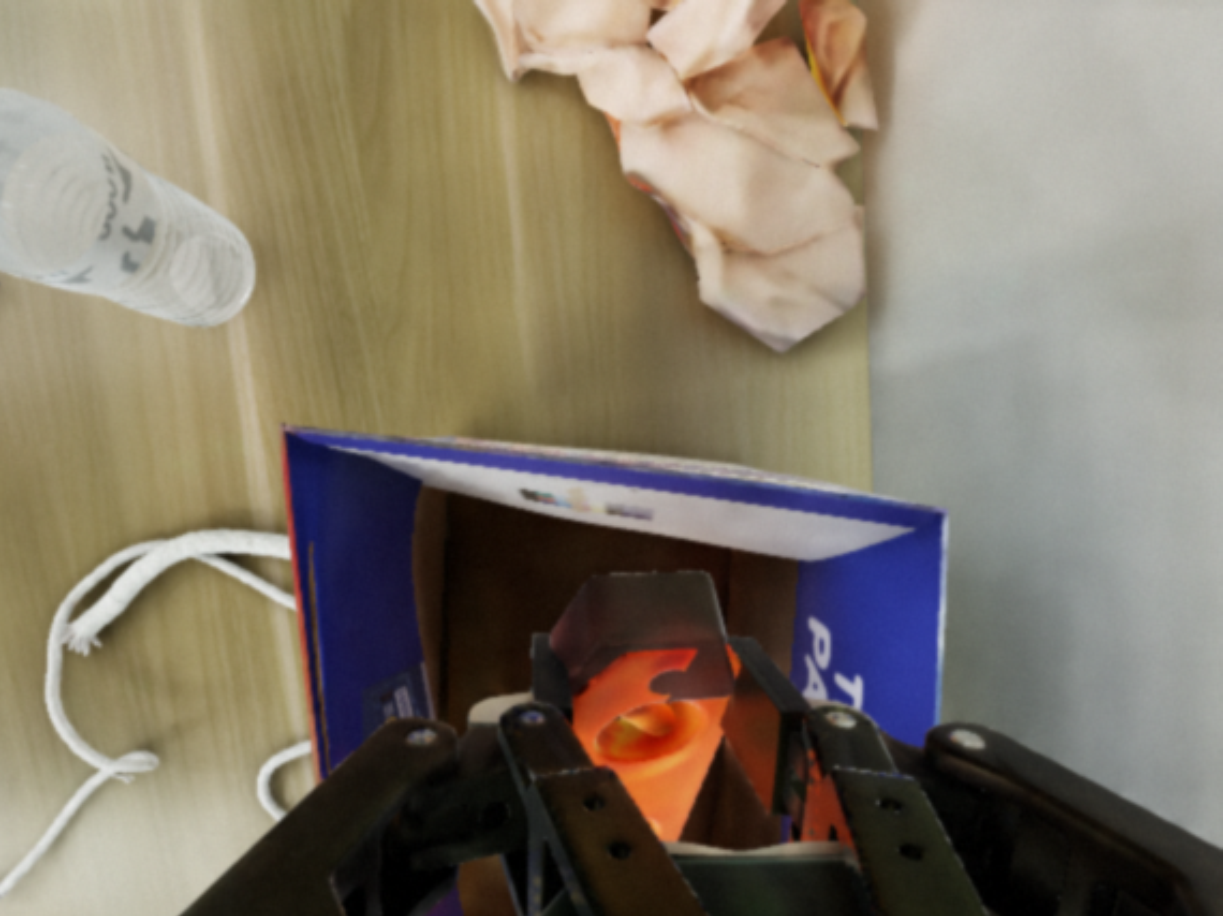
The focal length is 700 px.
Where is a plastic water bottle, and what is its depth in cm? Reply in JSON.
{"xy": [104, 198], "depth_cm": 25.0}
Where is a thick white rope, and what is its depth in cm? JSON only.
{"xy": [213, 543], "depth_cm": 39.2}
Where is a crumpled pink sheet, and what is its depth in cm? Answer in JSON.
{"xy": [777, 219], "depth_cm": 34.6}
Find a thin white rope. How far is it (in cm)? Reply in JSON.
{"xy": [134, 762], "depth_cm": 38.9}
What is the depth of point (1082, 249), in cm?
23.7
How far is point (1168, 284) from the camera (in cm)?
20.7
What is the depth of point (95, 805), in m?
0.430
